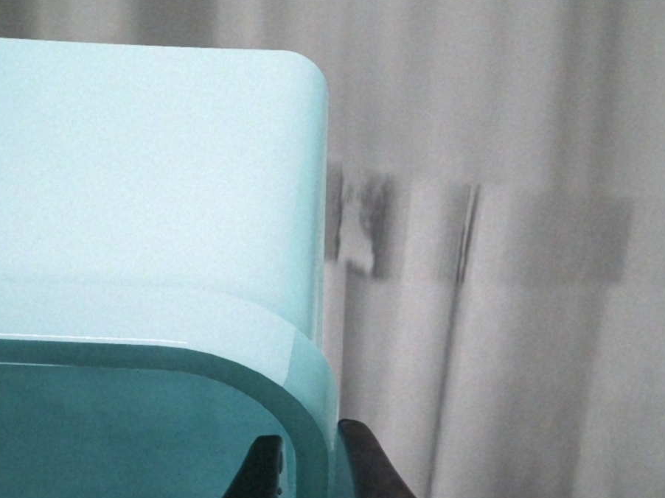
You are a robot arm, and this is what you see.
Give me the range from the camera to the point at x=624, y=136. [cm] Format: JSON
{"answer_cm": 50.7}

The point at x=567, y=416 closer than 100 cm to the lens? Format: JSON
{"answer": true}

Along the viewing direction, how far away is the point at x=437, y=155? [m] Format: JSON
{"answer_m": 0.481}

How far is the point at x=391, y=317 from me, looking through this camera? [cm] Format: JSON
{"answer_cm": 48.9}

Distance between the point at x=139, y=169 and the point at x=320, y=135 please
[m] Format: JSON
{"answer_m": 0.040}

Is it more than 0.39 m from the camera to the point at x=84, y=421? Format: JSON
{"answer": false}

